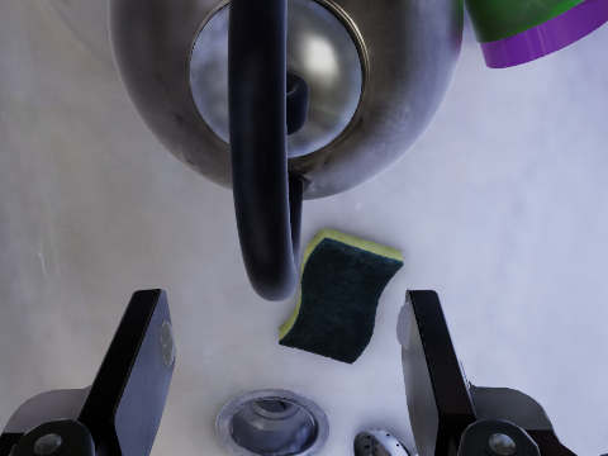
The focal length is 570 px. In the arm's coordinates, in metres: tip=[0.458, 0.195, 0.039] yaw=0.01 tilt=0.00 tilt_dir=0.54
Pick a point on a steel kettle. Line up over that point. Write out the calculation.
Steel kettle: at (256, 175)
Spot straight below the gripper: (298, 118)
Gap right in the picture ≈ -0.009 m
Gap up in the picture ≈ 0.016 m, ignoring height (the point only appears below the landing spot because of the viewpoint)
Picture right, in the arm's axes = (cos(yaw), sin(yaw)) = (cos(0.01), sin(0.01)) = (1.000, 0.010)
Picture up, in the arm's axes = (-sin(yaw), cos(yaw)) = (-0.010, 1.000)
Move = gap right × picture right + gap up × picture up = -0.009 × (1.000, 0.010) + 0.016 × (-0.010, 1.000) = (-0.009, 0.016) m
Target = tip + move = (0.458, 0.195) + (-0.009, 0.016) = (0.449, 0.211) m
Length of the move = √((-0.009)² + 0.016²) = 0.018 m
Already lined up (within 0.02 m)? 0.018 < 0.02, so yes
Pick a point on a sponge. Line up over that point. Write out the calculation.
Sponge: at (336, 322)
Spot straight below the gripper: (298, 118)
Gap right in the picture ≈ 0.026 m
Gap up in the picture ≈ -0.221 m
Picture right, in the arm's axes = (cos(yaw), sin(yaw)) = (cos(0.01), sin(0.01)) = (1.000, 0.010)
Picture up, in the arm's axes = (-sin(yaw), cos(yaw)) = (-0.010, 1.000)
Move = gap right × picture right + gap up × picture up = 0.026 × (1.000, 0.010) + (-0.221) × (-0.010, 1.000) = (0.028, -0.221) m
Target = tip + move = (0.458, 0.195) + (0.028, -0.221) = (0.486, -0.026) m
Length of the move = √(0.028² + (-0.221)²) = 0.223 m
Already lined up (within 0.02 m)? 0.223 ≥ 0.02, so no
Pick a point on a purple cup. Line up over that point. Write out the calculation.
Purple cup: at (551, 36)
Spot straight below the gripper: (298, 118)
Gap right in the picture ≈ 0.132 m
Gap up in the picture ≈ 0.021 m
Picture right, in the arm's axes = (cos(yaw), sin(yaw)) = (cos(0.01), sin(0.01)) = (1.000, 0.010)
Picture up, in the arm's axes = (-sin(yaw), cos(yaw)) = (-0.010, 1.000)
Move = gap right × picture right + gap up × picture up = 0.132 × (1.000, 0.010) + 0.021 × (-0.010, 1.000) = (0.132, 0.022) m
Target = tip + move = (0.458, 0.195) + (0.132, 0.022) = (0.590, 0.217) m
Length of the move = √(0.132² + 0.022²) = 0.134 m
Already lined up (within 0.02 m)? 0.134 ≥ 0.02, so no
